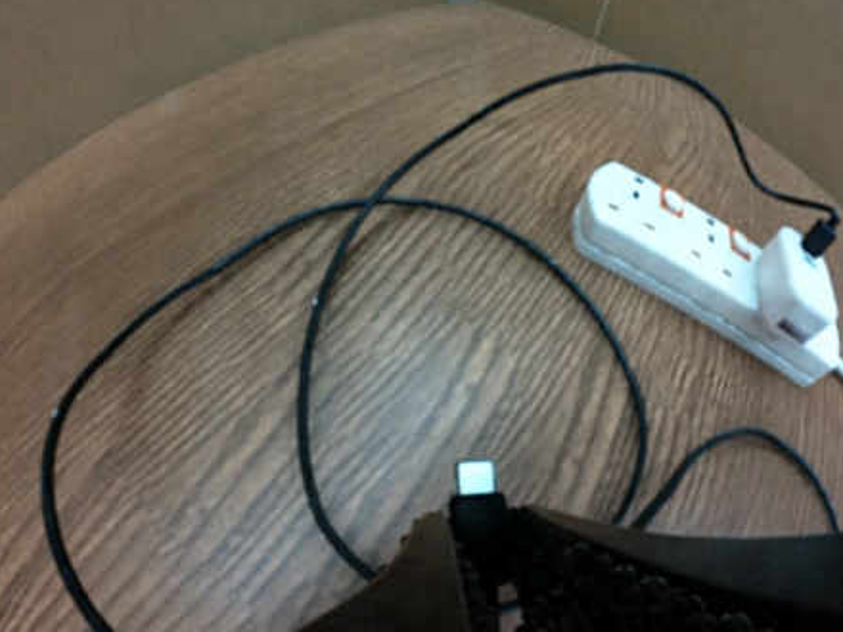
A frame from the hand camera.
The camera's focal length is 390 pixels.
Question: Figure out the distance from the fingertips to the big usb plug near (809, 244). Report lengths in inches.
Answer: 8.6 inches

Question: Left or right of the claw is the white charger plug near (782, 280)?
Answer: right

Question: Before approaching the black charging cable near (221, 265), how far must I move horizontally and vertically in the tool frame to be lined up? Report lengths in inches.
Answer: 3.9 inches to the left; 2.2 inches up

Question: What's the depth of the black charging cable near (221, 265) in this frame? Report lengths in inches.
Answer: 6.5 inches

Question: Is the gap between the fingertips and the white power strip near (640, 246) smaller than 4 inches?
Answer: nope

